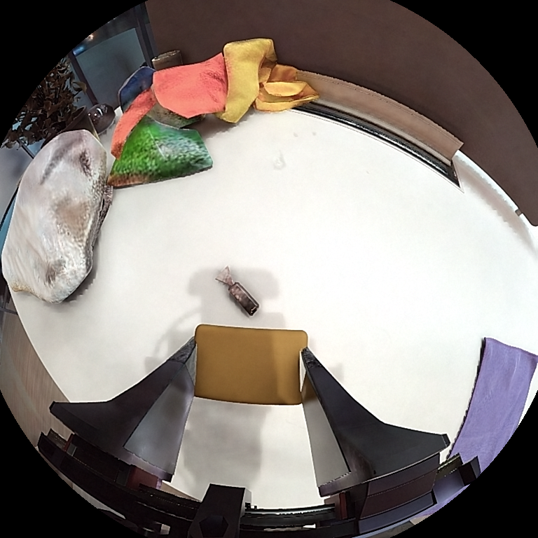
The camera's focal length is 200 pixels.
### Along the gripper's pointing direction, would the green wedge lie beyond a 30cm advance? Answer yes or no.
No

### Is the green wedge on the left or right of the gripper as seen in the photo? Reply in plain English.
I'm going with left.

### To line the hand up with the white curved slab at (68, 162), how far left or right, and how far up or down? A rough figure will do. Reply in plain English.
Go 22cm to the left and 14cm up.

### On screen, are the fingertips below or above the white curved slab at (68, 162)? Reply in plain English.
In the photo, the fingertips are below the white curved slab at (68, 162).

